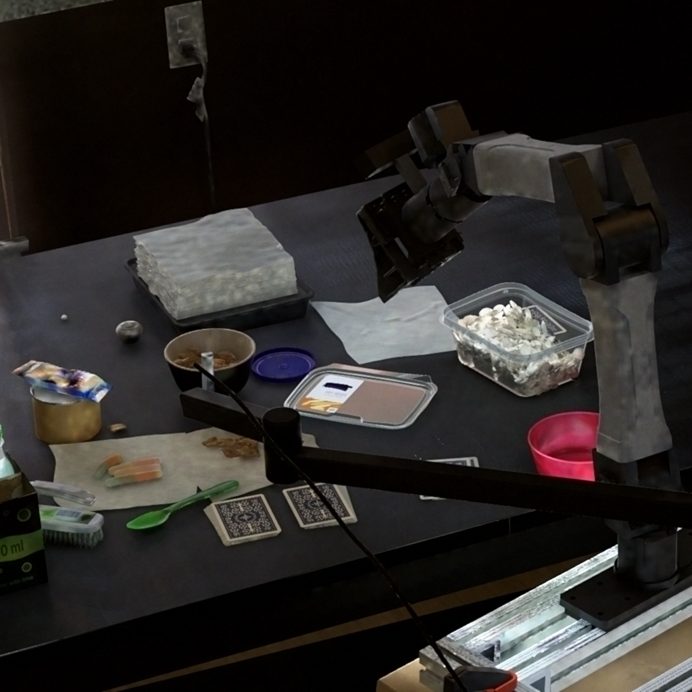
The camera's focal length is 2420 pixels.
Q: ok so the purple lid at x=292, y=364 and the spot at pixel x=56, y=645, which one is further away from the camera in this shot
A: Given the purple lid at x=292, y=364 and the spot at pixel x=56, y=645, the farther one from the lens is the purple lid at x=292, y=364.
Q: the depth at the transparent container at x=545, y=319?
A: The range from the camera to the transparent container at x=545, y=319 is 309cm.
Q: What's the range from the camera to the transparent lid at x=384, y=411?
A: In this image, the depth of the transparent lid at x=384, y=411 is roughly 298cm.
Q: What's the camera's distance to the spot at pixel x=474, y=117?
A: The spot at pixel x=474, y=117 lies at roughly 430cm from the camera.
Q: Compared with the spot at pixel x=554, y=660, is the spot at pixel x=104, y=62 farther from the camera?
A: Yes.
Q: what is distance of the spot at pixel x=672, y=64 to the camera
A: The spot at pixel x=672, y=64 is at a depth of 445cm.
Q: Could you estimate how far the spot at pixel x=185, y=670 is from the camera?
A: From the lens, the spot at pixel x=185, y=670 is about 380cm away.
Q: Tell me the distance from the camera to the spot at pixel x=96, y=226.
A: The spot at pixel x=96, y=226 appears at a camera distance of 406cm.
